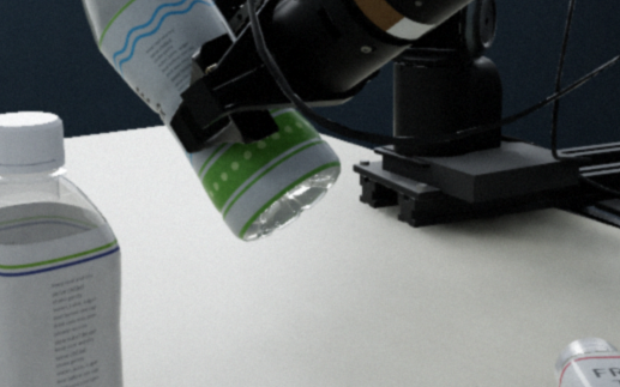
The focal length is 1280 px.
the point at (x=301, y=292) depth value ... 96.0 cm.
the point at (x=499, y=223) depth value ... 114.0 cm.
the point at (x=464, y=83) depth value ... 113.6 cm.
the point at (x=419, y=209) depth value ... 112.5 cm.
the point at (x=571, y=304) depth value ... 93.4 cm.
